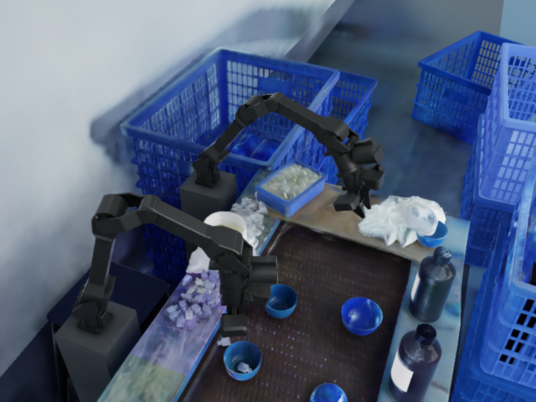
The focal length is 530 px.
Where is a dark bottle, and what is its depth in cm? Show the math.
Pixel: (417, 379)
Opposite edges: (393, 361), (433, 375)
Apparent size = √((433 − 393)² + (375 − 361)²) = 42 px
Physical size ≈ 8.3 cm
Depth = focal length × physical size ÷ apparent size = 530 × 8.3 ÷ 42 = 104.7 cm
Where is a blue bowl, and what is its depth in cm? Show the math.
Pixel: (368, 318)
Opposite edges: (341, 316), (382, 316)
Apparent size = 382 − 341 = 41 px
Physical size ≈ 10.0 cm
Depth = focal length × physical size ÷ apparent size = 530 × 10.0 ÷ 41 = 129.3 cm
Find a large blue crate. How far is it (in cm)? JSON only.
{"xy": [130, 125], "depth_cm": 199.9}
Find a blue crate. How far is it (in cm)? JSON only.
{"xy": [502, 169], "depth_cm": 249.6}
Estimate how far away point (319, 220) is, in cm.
159.5
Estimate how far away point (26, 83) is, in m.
1.501
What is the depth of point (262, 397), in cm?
118.4
